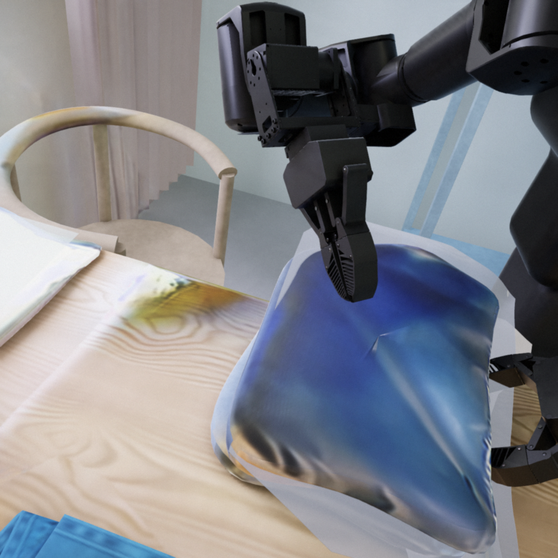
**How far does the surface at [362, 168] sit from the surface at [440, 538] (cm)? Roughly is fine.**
32 cm

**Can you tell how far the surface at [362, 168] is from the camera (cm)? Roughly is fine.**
43 cm

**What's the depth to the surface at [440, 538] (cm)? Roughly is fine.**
38 cm

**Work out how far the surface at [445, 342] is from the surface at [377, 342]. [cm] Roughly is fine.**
7 cm

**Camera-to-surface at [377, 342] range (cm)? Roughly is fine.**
49 cm

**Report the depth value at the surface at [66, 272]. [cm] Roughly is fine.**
61 cm

